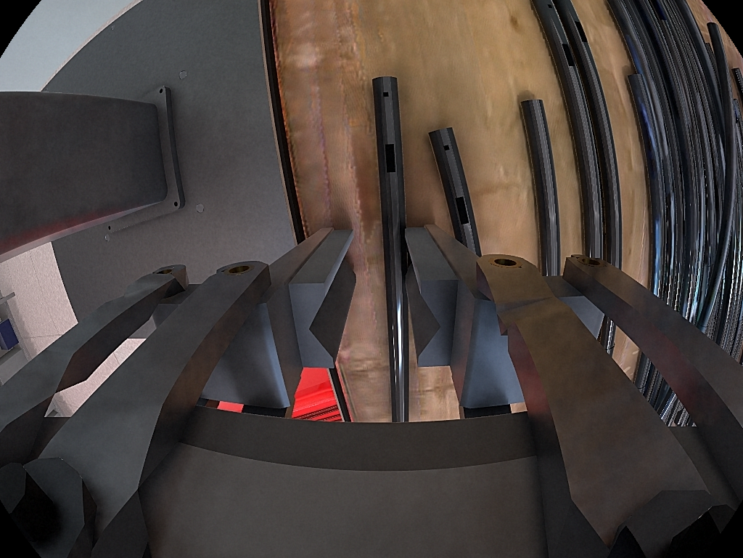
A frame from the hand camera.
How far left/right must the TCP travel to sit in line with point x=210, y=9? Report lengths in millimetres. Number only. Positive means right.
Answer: -225
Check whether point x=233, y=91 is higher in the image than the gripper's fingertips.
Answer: yes
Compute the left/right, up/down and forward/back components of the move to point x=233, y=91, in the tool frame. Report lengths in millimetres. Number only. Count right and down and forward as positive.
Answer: [-179, -142, 224]
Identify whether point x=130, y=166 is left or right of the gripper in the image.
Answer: left
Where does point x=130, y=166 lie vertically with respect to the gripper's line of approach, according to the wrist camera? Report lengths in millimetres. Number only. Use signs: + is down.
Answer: -66
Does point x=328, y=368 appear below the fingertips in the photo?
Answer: yes
